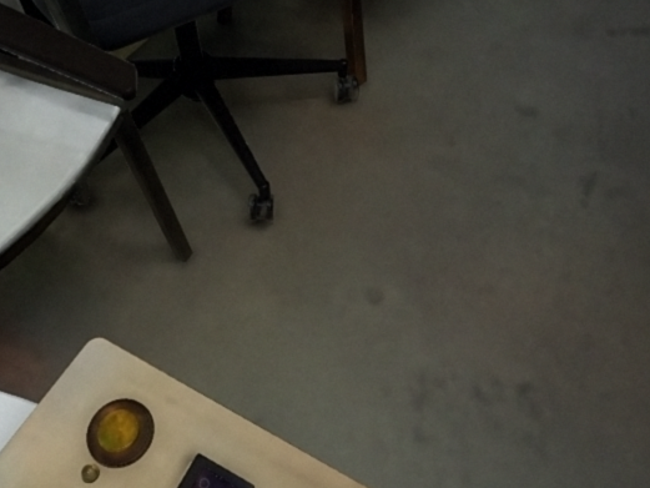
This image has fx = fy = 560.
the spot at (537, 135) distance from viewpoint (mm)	1360
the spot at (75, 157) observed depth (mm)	724
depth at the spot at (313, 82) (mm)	1473
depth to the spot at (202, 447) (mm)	180
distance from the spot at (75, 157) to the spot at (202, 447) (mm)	649
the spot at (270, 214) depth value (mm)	1164
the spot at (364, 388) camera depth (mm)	993
